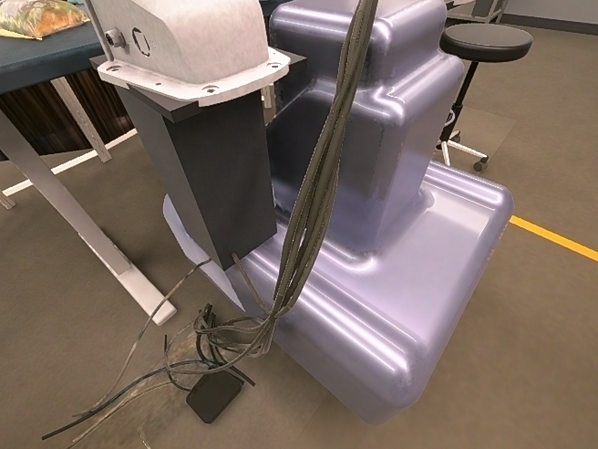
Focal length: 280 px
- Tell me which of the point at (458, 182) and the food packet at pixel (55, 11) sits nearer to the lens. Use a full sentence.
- From the camera's viewpoint, the closer of the point at (458, 182) and the food packet at pixel (55, 11) is the food packet at pixel (55, 11).
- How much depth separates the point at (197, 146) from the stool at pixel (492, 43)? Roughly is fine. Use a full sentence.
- Depth-wise, the stool at pixel (492, 43) exceeds the point at (197, 146) by 62 centimeters.
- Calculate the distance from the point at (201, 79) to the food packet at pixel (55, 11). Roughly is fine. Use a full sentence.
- The distance from the point at (201, 79) to the food packet at pixel (55, 11) is 42 centimeters.
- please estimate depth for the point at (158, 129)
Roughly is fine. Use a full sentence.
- Seen from the camera, the point at (158, 129) lies at a depth of 35 centimeters.
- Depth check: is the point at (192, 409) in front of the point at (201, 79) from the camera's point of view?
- no
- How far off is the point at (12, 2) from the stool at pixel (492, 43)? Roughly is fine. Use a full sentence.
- The actual distance between the stool at pixel (492, 43) and the point at (12, 2) is close to 125 centimeters.
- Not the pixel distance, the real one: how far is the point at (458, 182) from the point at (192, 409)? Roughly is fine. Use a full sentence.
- The distance of the point at (458, 182) from the point at (192, 409) is about 89 centimeters.
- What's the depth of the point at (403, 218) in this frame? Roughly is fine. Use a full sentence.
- The point at (403, 218) has a depth from the camera of 63 centimeters.
